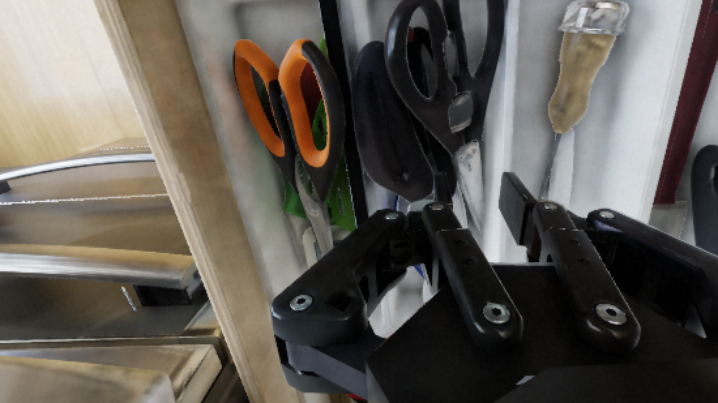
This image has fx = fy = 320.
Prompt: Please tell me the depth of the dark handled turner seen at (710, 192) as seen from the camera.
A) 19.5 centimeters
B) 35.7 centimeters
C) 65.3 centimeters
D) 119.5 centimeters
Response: A) 19.5 centimeters

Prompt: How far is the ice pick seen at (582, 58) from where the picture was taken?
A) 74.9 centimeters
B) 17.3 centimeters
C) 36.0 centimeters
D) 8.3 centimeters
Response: B) 17.3 centimeters

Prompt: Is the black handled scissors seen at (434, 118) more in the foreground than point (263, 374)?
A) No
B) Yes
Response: B) Yes

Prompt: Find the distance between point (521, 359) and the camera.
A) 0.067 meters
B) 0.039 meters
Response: A) 0.067 meters

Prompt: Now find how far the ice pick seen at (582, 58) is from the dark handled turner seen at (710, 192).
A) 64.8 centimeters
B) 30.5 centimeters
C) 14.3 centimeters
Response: C) 14.3 centimeters

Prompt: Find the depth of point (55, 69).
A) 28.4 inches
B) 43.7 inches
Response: B) 43.7 inches

